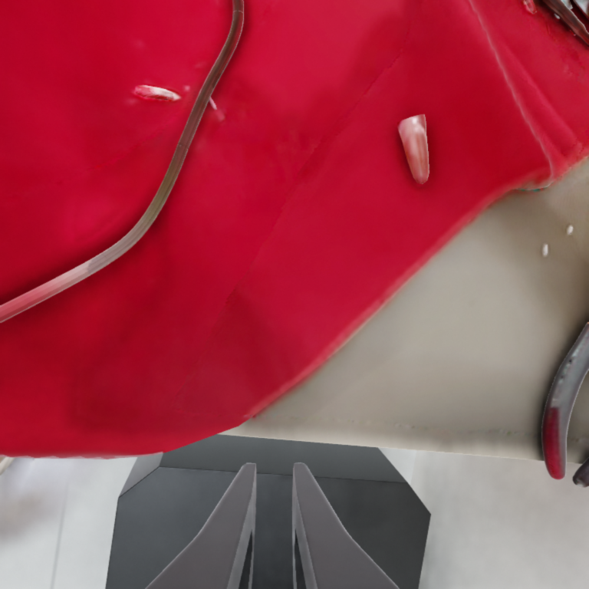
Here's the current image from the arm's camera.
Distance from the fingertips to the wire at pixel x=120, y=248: 9.9 cm.
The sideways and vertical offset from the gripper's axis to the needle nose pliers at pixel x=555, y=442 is 13.9 cm right and 5.4 cm down.
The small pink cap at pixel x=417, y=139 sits 15.0 cm from the gripper's fingertips.
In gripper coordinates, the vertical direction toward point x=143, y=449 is down.
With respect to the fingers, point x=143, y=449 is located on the left.
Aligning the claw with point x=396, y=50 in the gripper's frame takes 5.6 cm right and 12.8 cm up.
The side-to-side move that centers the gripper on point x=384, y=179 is 5.1 cm right.
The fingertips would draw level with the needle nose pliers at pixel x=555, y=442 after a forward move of 7.6 cm.
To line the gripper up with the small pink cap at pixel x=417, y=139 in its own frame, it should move 6.3 cm right and 8.8 cm up.
